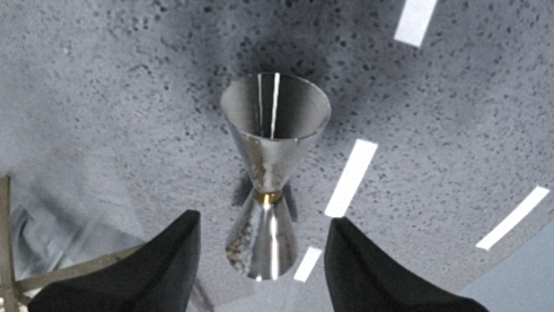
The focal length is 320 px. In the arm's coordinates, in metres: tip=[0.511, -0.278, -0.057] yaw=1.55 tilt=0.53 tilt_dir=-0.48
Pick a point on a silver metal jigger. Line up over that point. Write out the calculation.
Silver metal jigger: at (282, 119)
Going straight down, the gripper lands at: (280, 184)
Error right in the image ≈ -0.006 m
Error up in the image ≈ 0.018 m
Image right, in the arm's axes = (cos(yaw), sin(yaw)) = (cos(1.55), sin(1.55)) = (0.021, 1.000)
Image up, in the arm's axes = (-sin(yaw), cos(yaw)) = (-1.000, 0.021)
Move = error right × image right + error up × image up = -0.006 × (0.021, 1.000) + 0.018 × (-1.000, 0.021) = (-0.018, -0.006) m
New position = tip + move = (0.511, -0.278) + (-0.018, -0.006) = (0.493, -0.284) m
Distance to move = √((-0.018)² + (-0.006)²) = 0.019 m
Lined up before moving (within 0.02 m)? 0.019 < 0.02, so yes
